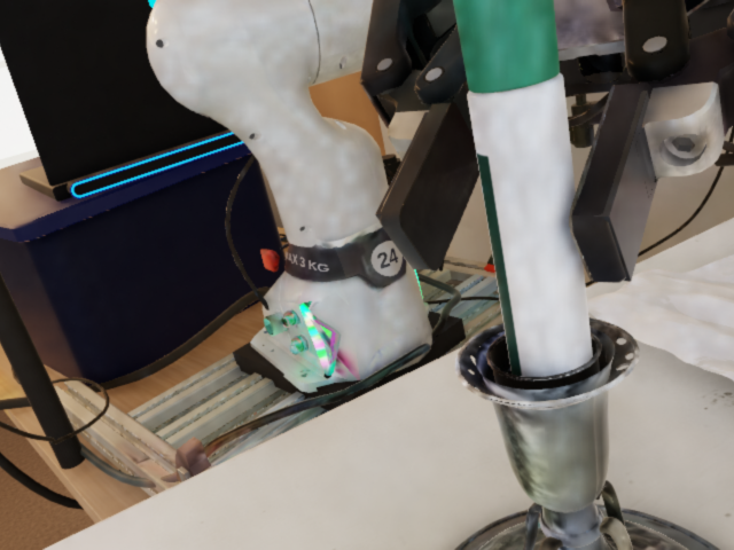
nearer the camera? point 564,298 or point 710,175
Answer in a sentence.
Answer:
Weighing point 564,298 against point 710,175 for camera distance, the nearer is point 564,298.
What's the distance from my viewpoint to point 262,54? Tell me briefly.
Answer:
The image puts point 262,54 at a depth of 54.5 centimetres.
Find the real distance, not the image one, between the marker at pixel 521,217 and point 180,119. Answer in a sentence.
Answer:
The distance of the marker at pixel 521,217 from point 180,119 is about 85.5 centimetres.
In this picture, how far from the camera is point 423,325? Tell me briefly.
Answer:
The camera's distance to point 423,325 comes out to 69.4 centimetres.
For the log: distance between point 30,36 and point 262,54? Answer in a sentence.
Answer:
The segment joining point 30,36 and point 262,54 has a length of 37.6 centimetres.
In this picture, how far from the camera is the marker at pixel 521,217? Tell me briefly.
Answer:
The marker at pixel 521,217 sits 13.0 centimetres from the camera.
